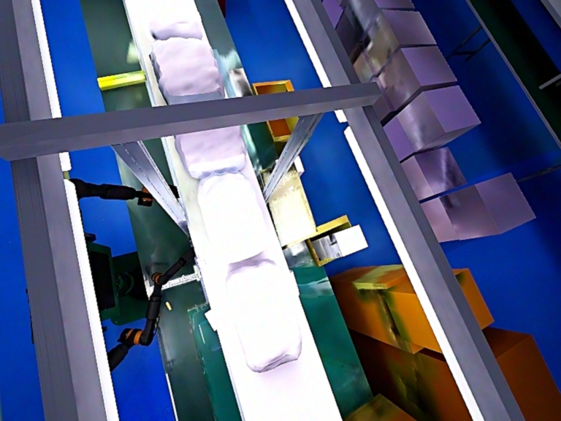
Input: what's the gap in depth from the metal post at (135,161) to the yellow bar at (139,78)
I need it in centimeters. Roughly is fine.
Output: 110
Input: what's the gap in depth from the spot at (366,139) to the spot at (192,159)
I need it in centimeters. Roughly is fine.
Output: 39
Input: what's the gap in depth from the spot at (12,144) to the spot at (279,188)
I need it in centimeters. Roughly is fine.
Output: 103
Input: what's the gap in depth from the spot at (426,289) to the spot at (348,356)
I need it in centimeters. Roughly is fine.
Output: 89
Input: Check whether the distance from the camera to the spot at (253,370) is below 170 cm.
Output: Yes
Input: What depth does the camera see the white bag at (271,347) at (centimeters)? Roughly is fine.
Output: 88
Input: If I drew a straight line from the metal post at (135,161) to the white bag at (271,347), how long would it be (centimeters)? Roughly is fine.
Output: 80
